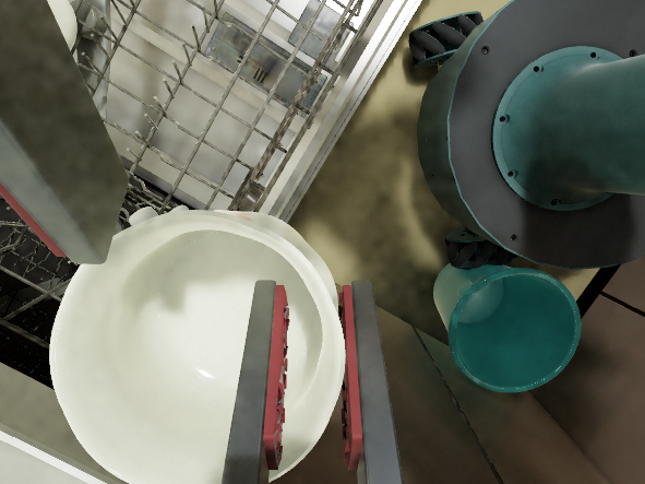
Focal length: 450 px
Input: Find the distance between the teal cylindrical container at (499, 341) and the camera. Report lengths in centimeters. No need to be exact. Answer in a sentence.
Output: Seen from the camera, the teal cylindrical container at (499, 341) lies at a depth of 96cm.
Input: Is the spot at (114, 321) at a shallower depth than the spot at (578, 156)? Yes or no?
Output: yes
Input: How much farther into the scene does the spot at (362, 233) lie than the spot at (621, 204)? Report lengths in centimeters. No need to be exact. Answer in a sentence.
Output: From the camera, the spot at (362, 233) is more distant than the spot at (621, 204) by 27cm.
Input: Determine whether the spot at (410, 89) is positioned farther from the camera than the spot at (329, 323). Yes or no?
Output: yes
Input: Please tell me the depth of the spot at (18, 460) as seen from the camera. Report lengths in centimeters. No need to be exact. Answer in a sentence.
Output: From the lens, the spot at (18, 460) is about 16cm away.
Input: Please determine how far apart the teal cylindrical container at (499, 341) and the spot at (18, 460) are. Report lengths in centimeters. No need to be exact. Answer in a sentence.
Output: The teal cylindrical container at (499, 341) and the spot at (18, 460) are 94cm apart.
